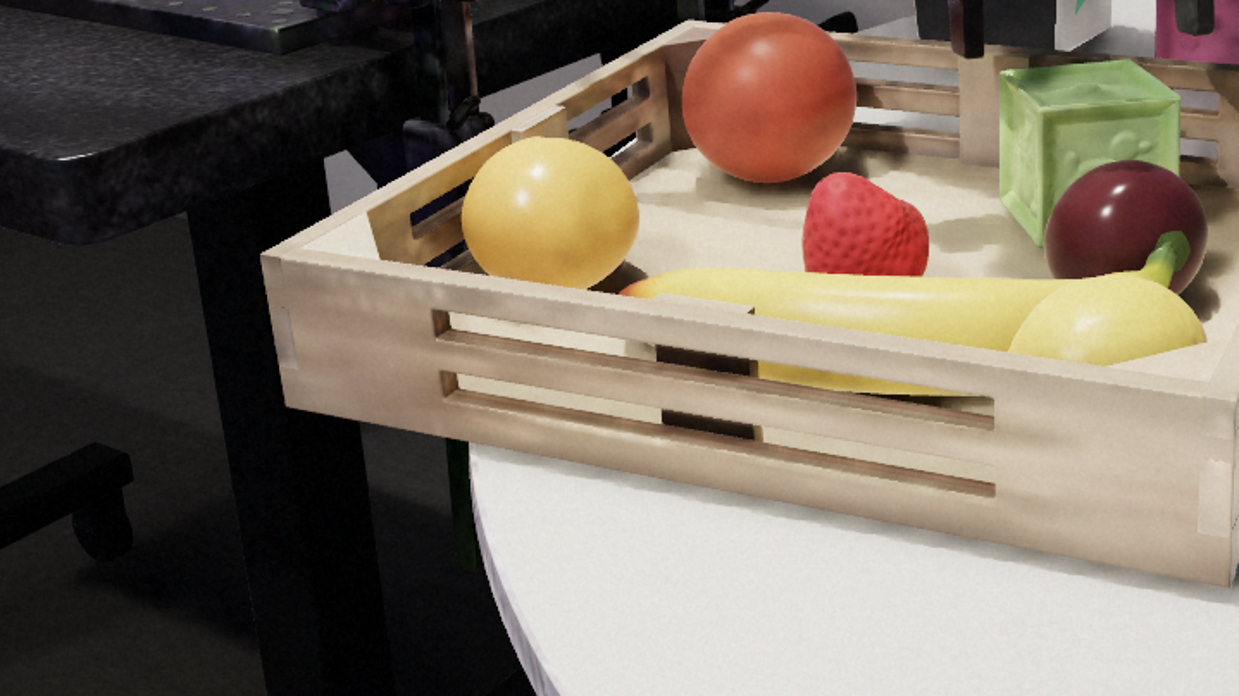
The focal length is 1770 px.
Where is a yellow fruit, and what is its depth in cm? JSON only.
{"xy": [528, 193], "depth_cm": 59.6}
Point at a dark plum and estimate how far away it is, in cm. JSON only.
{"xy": [1108, 224], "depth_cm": 57.4}
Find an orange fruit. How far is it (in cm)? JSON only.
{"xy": [778, 90], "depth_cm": 68.5}
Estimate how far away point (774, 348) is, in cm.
47.9
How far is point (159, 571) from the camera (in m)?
1.861
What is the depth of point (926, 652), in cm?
42.9
